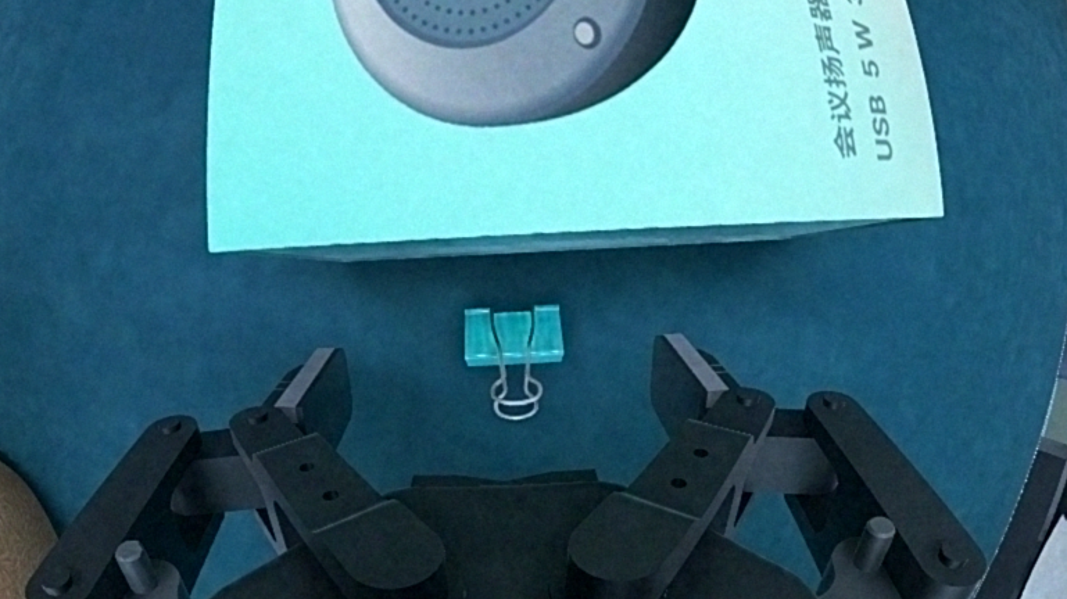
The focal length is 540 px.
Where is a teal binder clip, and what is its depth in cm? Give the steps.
Position in the image: (529, 332)
Opposite edges: (467, 365), (561, 360)
Size in pixels = √((561 − 467)² + (365 − 360)²) = 94 px
Actual size ≈ 3.1 cm
Depth = focal length × actual size / size in pixels = 540 × 3.1 / 94 = 17.8 cm
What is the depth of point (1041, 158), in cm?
16.1
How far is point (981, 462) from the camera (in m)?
0.163
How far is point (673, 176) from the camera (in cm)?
9.6
